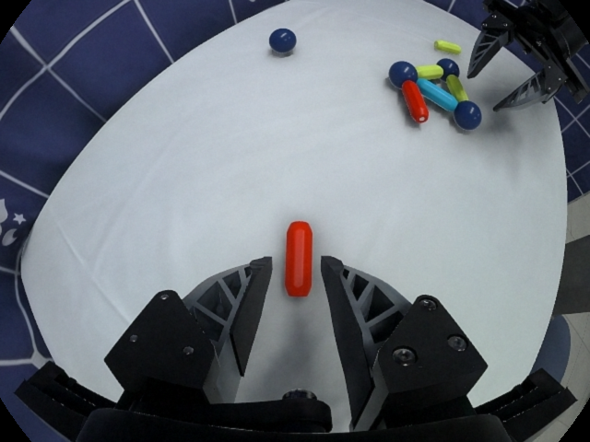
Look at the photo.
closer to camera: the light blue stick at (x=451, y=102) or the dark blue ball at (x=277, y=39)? the light blue stick
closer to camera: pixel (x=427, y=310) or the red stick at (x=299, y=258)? pixel (x=427, y=310)
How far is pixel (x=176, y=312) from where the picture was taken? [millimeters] ~53 millimeters
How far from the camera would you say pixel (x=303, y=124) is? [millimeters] ~211 millimeters
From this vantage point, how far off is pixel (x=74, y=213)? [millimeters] ~191 millimeters
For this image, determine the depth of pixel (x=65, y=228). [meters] ~0.186 meters
